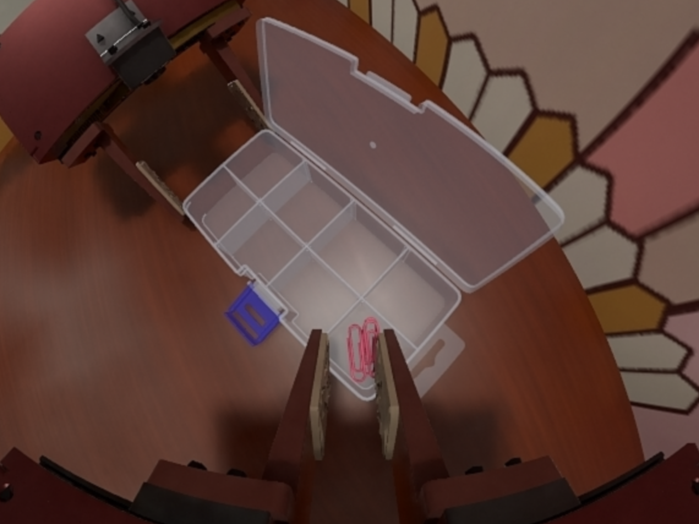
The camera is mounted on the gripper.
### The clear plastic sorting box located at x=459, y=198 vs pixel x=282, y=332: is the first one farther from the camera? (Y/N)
N

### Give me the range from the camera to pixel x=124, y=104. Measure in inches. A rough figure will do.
Looks like 8 in.

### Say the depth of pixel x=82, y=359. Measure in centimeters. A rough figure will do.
14 cm.

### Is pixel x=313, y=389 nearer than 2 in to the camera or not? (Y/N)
N

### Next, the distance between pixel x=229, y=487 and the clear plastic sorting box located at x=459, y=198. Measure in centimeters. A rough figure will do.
Roughly 10 cm in a straight line.

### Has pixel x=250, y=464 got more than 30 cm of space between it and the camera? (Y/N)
N

